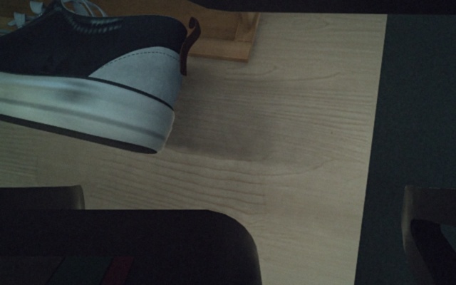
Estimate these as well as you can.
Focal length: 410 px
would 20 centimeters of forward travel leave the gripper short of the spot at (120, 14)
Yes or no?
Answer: Yes
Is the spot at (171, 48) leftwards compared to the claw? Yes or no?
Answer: Yes
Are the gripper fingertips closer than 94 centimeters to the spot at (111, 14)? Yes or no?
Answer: Yes
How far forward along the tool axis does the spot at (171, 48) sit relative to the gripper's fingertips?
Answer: 14.0 centimeters
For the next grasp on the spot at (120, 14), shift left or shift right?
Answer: Left
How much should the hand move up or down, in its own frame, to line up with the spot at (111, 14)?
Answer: Up 6.7 centimeters
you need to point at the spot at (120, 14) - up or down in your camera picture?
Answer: Up
